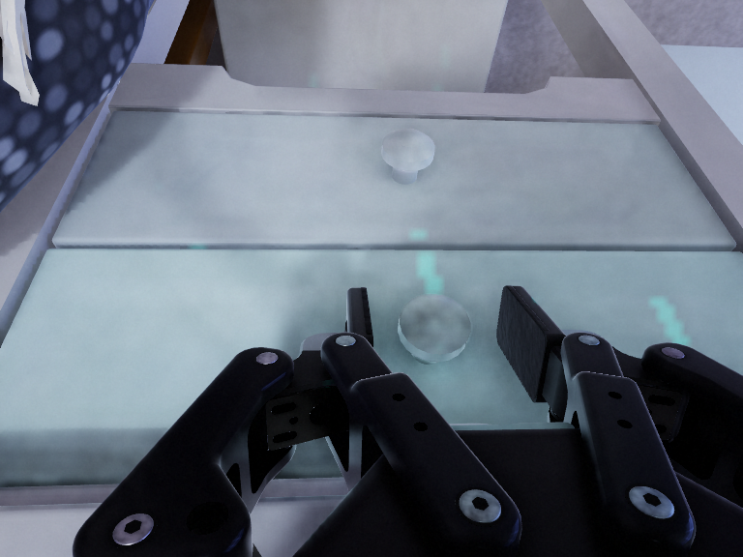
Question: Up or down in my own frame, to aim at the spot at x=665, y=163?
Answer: up

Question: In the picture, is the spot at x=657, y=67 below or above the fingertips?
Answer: above

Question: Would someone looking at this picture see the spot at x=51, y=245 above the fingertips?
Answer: yes

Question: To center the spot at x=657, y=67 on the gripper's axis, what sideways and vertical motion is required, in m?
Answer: 0.170 m to the right, 0.080 m up

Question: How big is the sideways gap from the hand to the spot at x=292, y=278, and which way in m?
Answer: 0.050 m to the left

